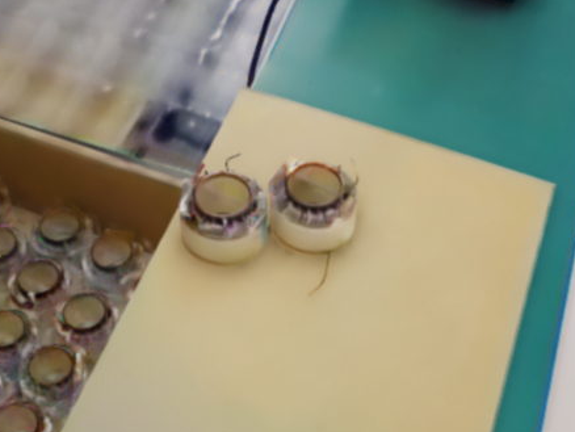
1. Say the depth of the short hollow cylinder located at (51, 275).
1045 millimeters
2. Say the depth of the spot at pixel (317, 13).
910 millimeters
3. Say the depth of the white hollow cylinder located at (324, 181).
767 millimeters
4. Say the depth of the spot at pixel (129, 263).
1040 millimeters
5. Say the depth of the spot at pixel (520, 243).
768 millimeters
6. Say the depth of the spot at pixel (435, 46).
889 millimeters
